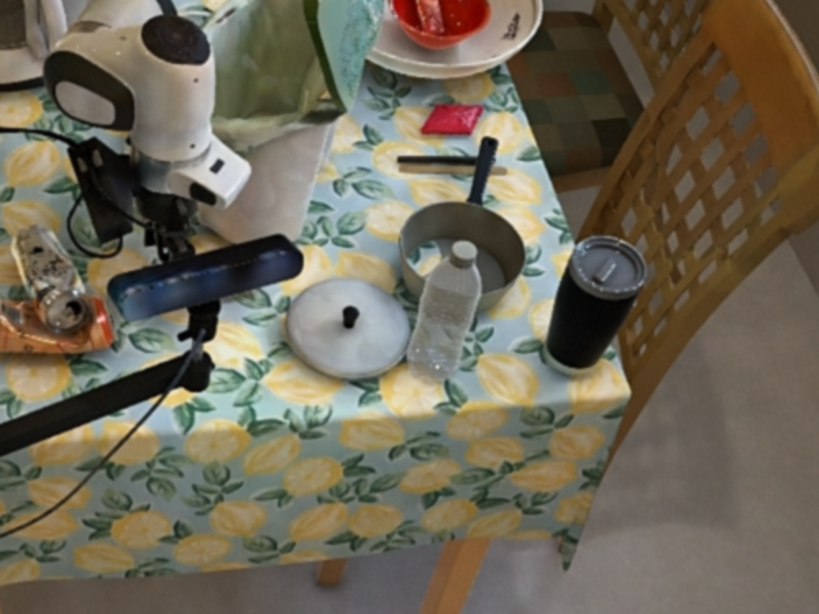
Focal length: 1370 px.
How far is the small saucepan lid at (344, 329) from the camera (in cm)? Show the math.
Real size ≈ 15.2 cm
Edges: (285, 329), (409, 329)
Apparent size = 409 − 285 = 124 px
Depth = focal length × real size ÷ apparent size = 1370 × 15.2 ÷ 124 = 167.9 cm
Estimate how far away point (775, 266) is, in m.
2.892
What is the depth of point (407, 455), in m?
1.684
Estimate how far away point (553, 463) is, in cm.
175.5
